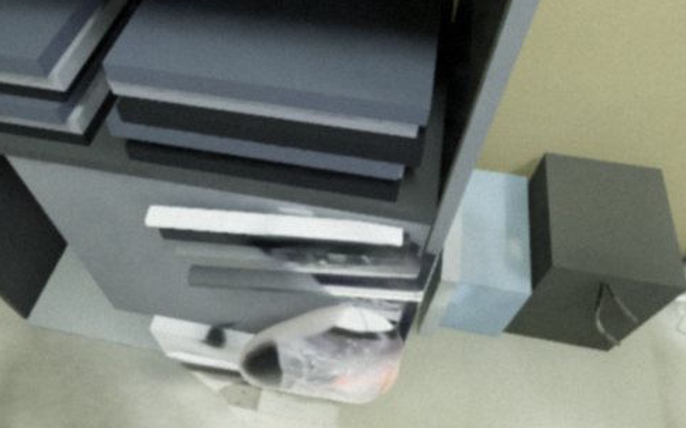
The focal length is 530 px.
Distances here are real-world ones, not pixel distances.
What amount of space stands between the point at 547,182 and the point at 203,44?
879mm

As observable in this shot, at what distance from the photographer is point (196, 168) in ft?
2.255

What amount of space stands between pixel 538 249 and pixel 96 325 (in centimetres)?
107.3

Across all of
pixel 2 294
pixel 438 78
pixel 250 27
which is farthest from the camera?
pixel 2 294

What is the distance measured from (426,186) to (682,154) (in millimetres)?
815

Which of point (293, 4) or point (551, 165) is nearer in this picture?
point (293, 4)

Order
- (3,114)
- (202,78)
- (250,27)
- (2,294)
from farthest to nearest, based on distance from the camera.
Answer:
1. (2,294)
2. (3,114)
3. (250,27)
4. (202,78)

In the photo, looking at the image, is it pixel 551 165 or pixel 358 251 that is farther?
pixel 551 165

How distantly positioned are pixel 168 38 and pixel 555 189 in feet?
2.997

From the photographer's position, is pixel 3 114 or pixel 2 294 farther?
pixel 2 294

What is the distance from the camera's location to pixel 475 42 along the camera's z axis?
670mm

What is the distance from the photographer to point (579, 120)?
1.172 m

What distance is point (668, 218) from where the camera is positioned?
3.838 feet

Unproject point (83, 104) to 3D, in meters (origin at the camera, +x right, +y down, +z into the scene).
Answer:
(-0.343, -0.144, 0.678)

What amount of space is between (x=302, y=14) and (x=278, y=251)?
31.9 cm

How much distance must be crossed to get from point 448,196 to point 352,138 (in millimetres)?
134

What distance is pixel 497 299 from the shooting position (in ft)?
3.928

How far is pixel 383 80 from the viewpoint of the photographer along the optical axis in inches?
22.39

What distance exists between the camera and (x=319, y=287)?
77.8cm

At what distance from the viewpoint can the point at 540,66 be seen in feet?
3.538

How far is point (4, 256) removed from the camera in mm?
1172

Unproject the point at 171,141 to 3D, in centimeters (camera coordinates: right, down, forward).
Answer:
(-21.2, -8.9, 63.8)

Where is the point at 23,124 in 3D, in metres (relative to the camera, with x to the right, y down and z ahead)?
(-0.432, -0.121, 0.687)
